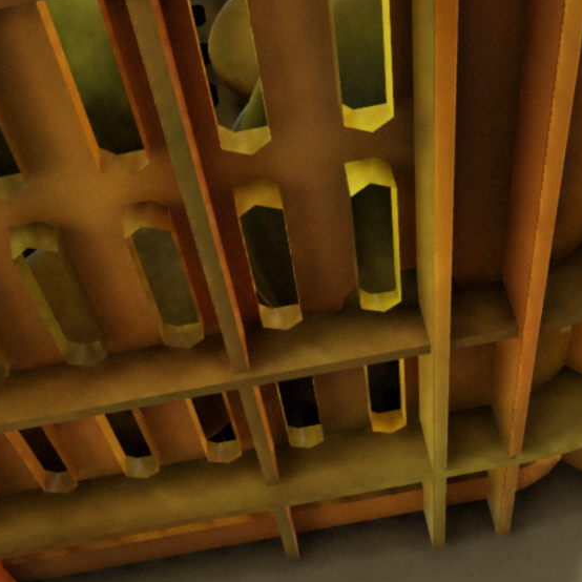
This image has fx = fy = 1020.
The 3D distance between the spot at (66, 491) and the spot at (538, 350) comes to 92 millimeters.
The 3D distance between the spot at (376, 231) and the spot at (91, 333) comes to 66 millimeters.
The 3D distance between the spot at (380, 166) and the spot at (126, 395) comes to 55 millimeters.
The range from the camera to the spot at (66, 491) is 193 millimeters.
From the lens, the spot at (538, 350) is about 189 millimeters away.
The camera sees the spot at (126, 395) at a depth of 161 millimeters.
